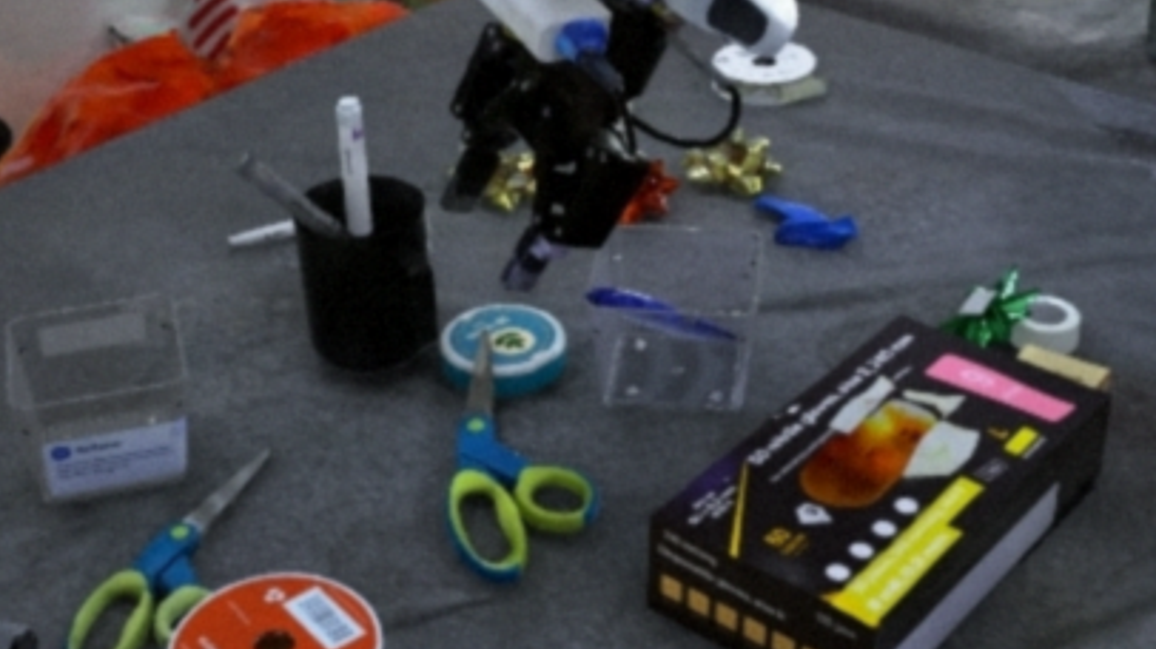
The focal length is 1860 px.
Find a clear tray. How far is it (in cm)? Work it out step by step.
Pixel: (75, 391)
Edge pixels: (83, 307), (116, 491)
Span in the image = √((116 − 83)² + (491 − 307)²) = 187 px
True span ≈ 11.7 cm
Depth = focal length × true span / span in the image = 1860 × 11.7 / 187 = 116.4 cm
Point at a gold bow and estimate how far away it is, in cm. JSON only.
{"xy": [747, 163], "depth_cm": 134.7}
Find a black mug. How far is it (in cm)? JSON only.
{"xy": [351, 280], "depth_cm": 113.3}
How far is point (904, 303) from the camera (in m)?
1.205
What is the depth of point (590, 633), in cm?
95.2
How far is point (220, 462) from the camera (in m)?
1.104
